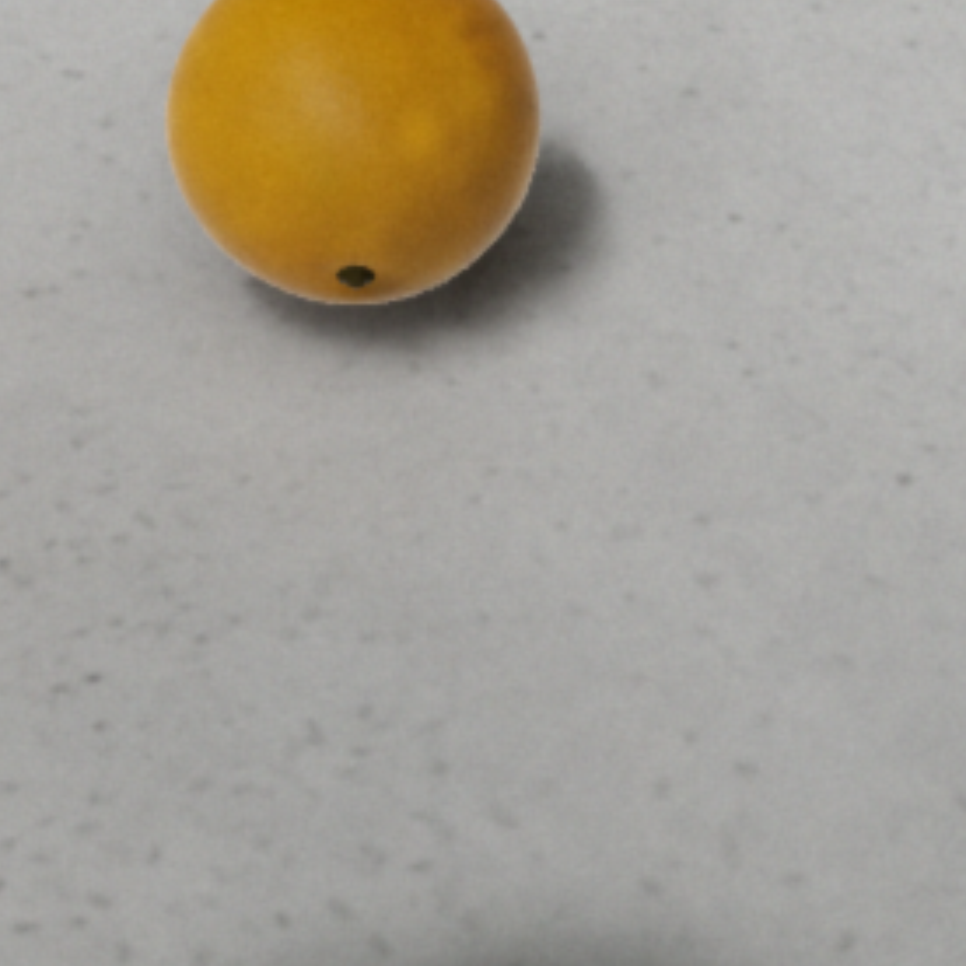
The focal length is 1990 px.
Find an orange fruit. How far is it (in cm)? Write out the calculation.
Location: (379, 89)
Edges: (189, 37), (521, 203)
Size in pixels = sqrt((521 - 189)^2 + (203 - 37)^2) = 371 px
Actual size ≈ 5.8 cm
Depth = focal length * actual size / size in pixels = 1990 * 5.8 / 371 = 31.1 cm
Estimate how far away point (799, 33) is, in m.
0.384
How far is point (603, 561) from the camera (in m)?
0.301
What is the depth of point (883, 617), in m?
0.293
